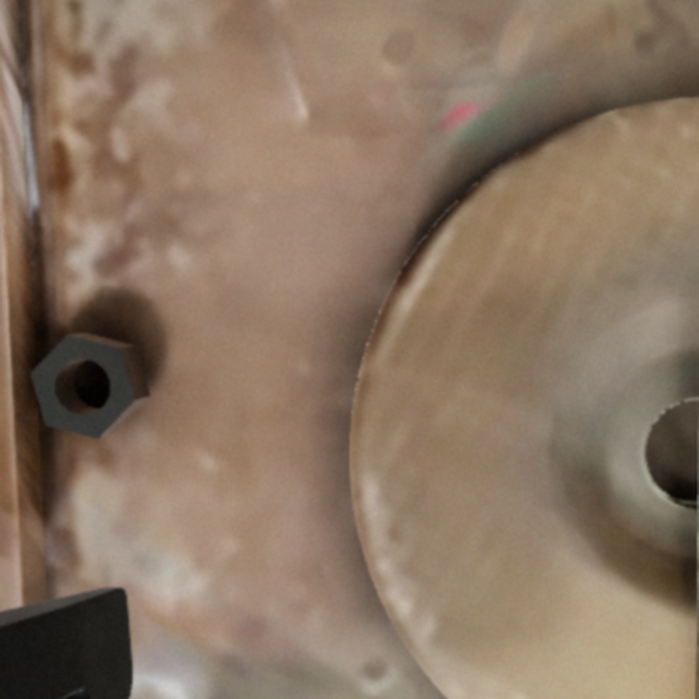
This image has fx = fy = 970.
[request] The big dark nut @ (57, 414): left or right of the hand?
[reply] left
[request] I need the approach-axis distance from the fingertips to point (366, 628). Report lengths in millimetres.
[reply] 76 millimetres
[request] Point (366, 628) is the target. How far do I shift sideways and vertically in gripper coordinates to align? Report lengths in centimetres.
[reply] 1.2 centimetres left; 4.4 centimetres down
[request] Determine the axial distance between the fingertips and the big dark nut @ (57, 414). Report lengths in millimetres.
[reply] 75 millimetres
